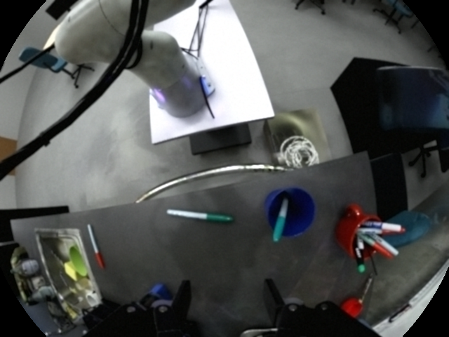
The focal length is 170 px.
In this wrist-cam shot, is the white marker @ (379, 225) right of the fingers? Reply YES or NO.
Answer: YES
What is the Euclidean distance from the gripper fingertips to the green red marker @ (376, 246) in millimetres? Just the number.
Answer: 317
Homework: given the wrist camera view, must the robot's hand move up or down to point directly at the curved silver bar @ (277, 170)?
Answer: up
Determine if the end effector, advanced 80 mm along its pointing direction, would still be short of the white marker @ (379, 225). Reply YES or NO.
Answer: YES
Do I correct left or right to get aligned with the surface at (391, 250)?
Answer: right
Question for the scene: gripper goes 100 mm ahead in its facing direction — is the surface at (332, 252) still beyond it? Reply YES or NO.
Answer: YES
How far does the arm still need to advance before the fingertips are even with the red cup @ (345, 238) in millimetres? Just the number.
Answer: 137
How far does the hand need to go straight ahead to be even with the curved silver bar @ (277, 170) in millimetres? Just the number.
Answer: 307
